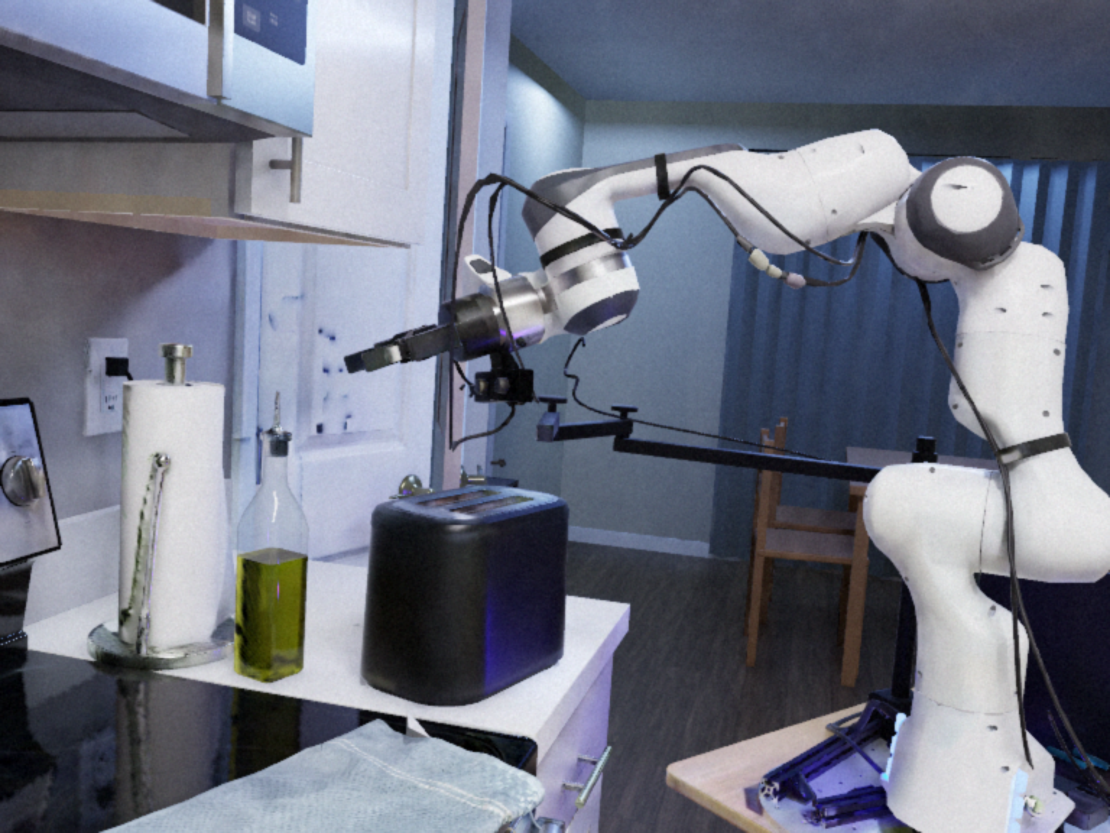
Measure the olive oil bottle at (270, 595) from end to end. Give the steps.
Actual span ≈ 23.4 cm
Edges: (267, 682), (275, 457)
Apparent span = √((275 − 267)² + (682 − 457)²) = 225 px
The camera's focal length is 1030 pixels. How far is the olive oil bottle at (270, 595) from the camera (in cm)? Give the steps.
Distance = focal length × actual span / apparent span = 1030 × 23.4 / 225 = 107.1 cm
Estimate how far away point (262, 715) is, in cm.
99.8
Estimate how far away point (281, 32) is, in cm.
90.9
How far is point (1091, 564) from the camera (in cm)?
102.7
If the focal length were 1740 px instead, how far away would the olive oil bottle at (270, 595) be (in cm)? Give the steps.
Distance = focal length × actual span / apparent span = 1740 × 23.4 / 225 = 181.0 cm
